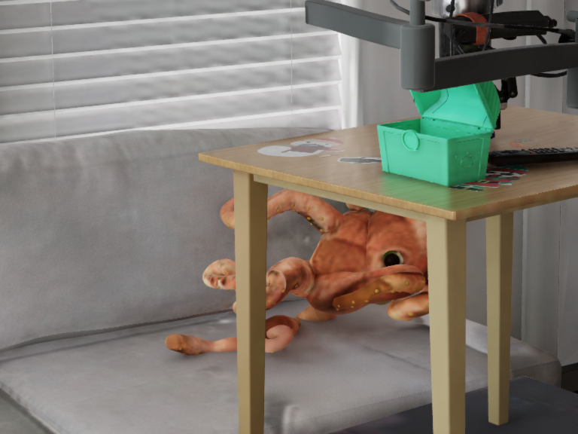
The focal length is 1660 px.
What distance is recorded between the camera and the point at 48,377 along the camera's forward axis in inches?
117.84

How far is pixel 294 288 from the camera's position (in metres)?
3.069

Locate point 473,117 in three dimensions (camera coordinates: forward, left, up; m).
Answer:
(2.116, -0.236, 0.127)

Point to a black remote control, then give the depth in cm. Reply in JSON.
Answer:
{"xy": [513, 156], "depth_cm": 216.1}

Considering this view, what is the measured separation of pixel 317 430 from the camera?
2797 millimetres

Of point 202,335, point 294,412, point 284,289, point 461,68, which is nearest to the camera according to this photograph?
point 461,68

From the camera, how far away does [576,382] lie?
402.3cm

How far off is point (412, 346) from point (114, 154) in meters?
0.678

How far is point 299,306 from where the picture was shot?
3.383m

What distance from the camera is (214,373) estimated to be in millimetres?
2976

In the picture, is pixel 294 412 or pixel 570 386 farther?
pixel 570 386

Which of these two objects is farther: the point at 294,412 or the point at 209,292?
the point at 209,292

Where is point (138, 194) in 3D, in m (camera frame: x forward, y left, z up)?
(3.195, 0.291, 0.043)

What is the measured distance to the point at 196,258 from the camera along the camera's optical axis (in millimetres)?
3265

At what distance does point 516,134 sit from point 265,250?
0.409 m

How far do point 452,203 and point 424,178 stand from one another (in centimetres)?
12.9

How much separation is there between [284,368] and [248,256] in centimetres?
73.2

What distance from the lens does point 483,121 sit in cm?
210.0
